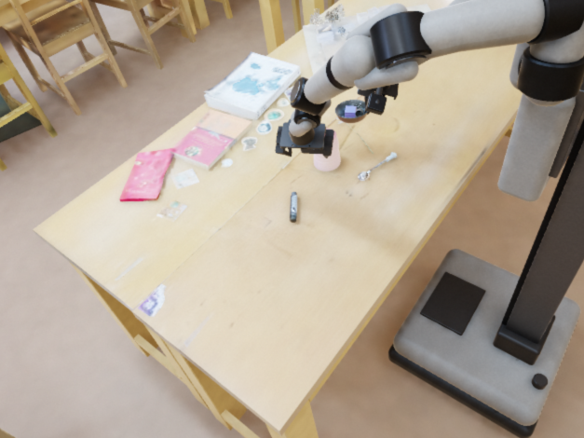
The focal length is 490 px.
The vector from the pink pouch near column 141, row 176 to the pink book near column 206, row 133 has a length of 0.8 feet.
As for the white book near column 272, row 74 and the pink pouch near column 141, row 176, the farther away is the white book.
In camera coordinates, the pink book near column 206, row 133 has a depth of 5.1 feet.
The estimated depth of the surface at column 550, row 36 from the camera is 2.3 feet.
